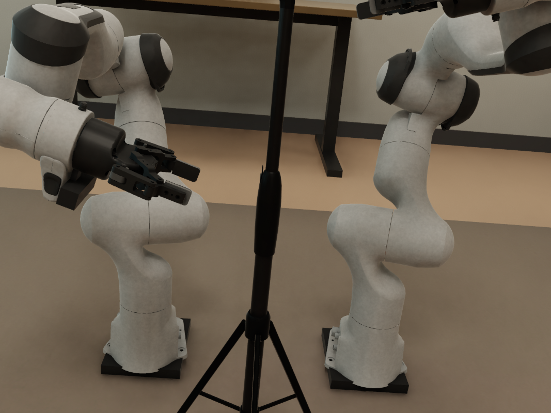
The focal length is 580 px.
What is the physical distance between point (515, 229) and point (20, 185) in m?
1.923

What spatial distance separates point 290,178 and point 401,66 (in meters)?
1.417

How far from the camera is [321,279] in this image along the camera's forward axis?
5.678 ft

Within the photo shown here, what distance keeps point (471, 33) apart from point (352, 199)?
4.591ft

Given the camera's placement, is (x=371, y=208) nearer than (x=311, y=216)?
Yes

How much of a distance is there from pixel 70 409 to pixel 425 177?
0.863 metres

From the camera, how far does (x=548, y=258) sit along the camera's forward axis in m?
2.018

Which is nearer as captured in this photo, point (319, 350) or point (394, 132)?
point (394, 132)

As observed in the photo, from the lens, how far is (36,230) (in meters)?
1.865

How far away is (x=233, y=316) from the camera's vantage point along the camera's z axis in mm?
1501

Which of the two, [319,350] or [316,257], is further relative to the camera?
[316,257]

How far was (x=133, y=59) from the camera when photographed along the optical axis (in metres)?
1.149

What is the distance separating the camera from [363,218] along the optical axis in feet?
3.810

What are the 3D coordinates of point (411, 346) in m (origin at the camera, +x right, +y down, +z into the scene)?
(0.341, 0.350, 1.450)

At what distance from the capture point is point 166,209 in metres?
1.131

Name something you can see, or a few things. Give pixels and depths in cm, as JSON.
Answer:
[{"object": "black phone stand", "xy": [265, 240], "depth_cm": 82.5}]

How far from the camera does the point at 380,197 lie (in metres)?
2.452

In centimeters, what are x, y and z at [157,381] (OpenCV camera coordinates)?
(-25.5, 37.8, 123.6)
